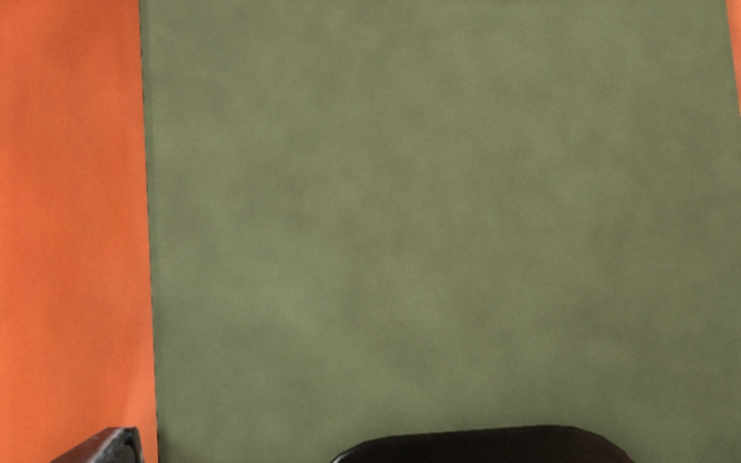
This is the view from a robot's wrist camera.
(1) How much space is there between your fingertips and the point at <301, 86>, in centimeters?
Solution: Approx. 5 centimeters.
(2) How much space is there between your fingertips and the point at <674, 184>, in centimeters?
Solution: Approx. 4 centimeters.
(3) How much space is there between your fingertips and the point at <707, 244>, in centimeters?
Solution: Approx. 3 centimeters.
